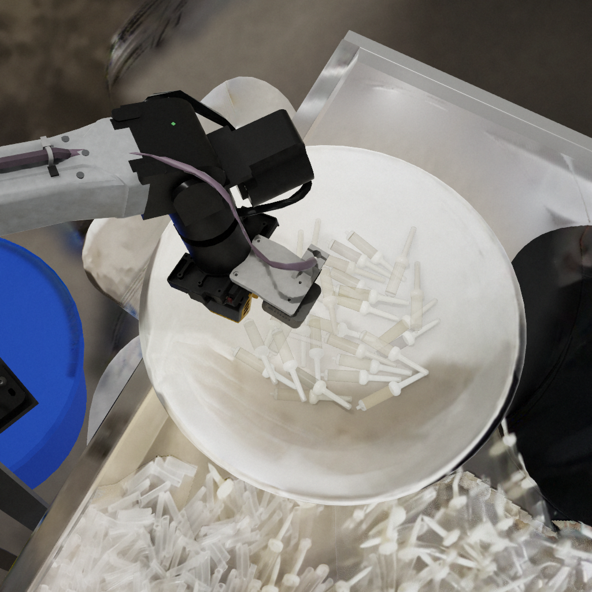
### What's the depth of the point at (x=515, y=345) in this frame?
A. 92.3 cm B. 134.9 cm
A

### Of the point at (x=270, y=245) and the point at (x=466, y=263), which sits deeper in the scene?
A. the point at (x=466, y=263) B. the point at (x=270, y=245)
A

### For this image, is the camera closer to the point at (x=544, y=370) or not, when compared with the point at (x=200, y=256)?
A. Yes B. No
B

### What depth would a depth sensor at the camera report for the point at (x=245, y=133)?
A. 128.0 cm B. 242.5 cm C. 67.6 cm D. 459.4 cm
C

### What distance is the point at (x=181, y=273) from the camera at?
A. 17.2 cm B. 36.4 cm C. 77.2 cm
C

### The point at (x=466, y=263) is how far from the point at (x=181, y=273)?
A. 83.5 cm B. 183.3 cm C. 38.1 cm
C

